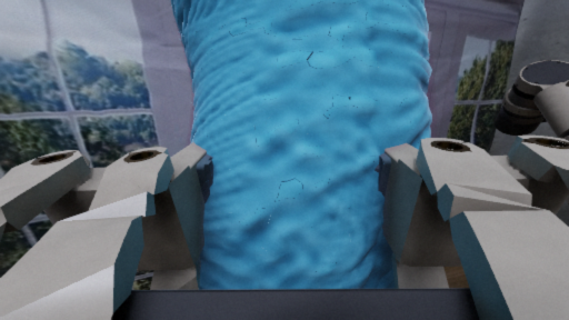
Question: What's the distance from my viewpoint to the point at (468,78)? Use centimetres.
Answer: ~67.5 cm

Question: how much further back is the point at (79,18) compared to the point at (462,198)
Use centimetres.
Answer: ~31.9 cm

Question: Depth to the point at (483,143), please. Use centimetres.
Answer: ~75.6 cm

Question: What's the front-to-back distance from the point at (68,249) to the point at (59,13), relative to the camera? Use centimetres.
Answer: ~31.5 cm

